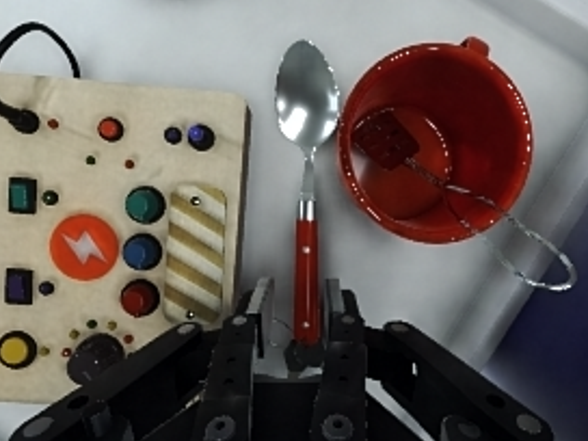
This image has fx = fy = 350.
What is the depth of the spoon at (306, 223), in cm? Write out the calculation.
Actual size: about 19.0 cm
Opposite edges: (306, 41), (306, 343)
Size in the image = 343 - 41 = 302 px
Distance from the camera = focal length * actual size / size in the image = 350 * 19.0 / 302 = 22.0 cm
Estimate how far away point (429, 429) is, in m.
0.110
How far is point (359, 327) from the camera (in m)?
0.128
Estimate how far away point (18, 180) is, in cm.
20.1
